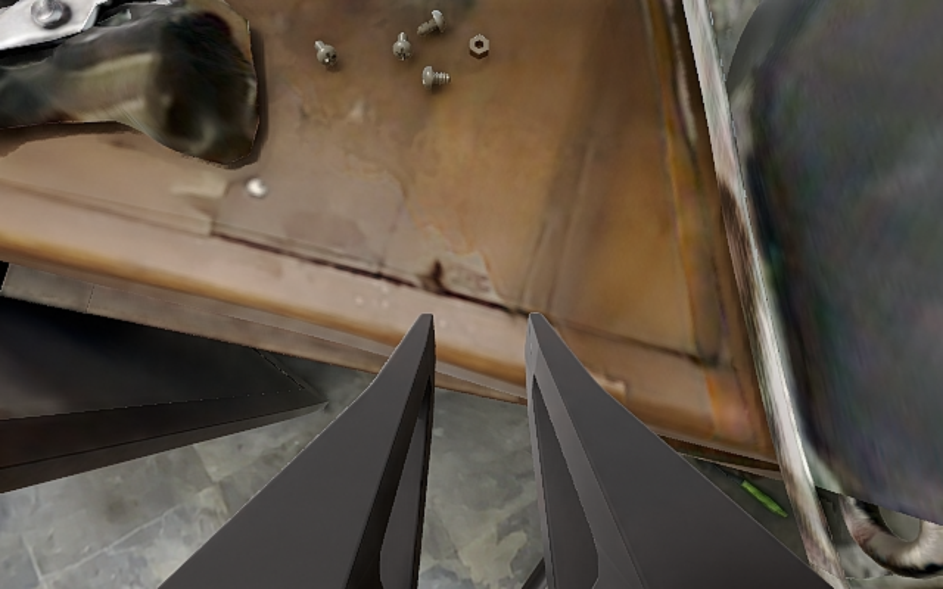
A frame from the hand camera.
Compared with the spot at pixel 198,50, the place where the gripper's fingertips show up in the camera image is lower.
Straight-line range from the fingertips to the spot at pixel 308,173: 10.5 cm.
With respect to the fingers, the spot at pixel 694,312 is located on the right.
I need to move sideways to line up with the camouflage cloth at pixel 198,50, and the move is 9.9 cm left.
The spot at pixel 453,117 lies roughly 10.2 cm from the fingertips.
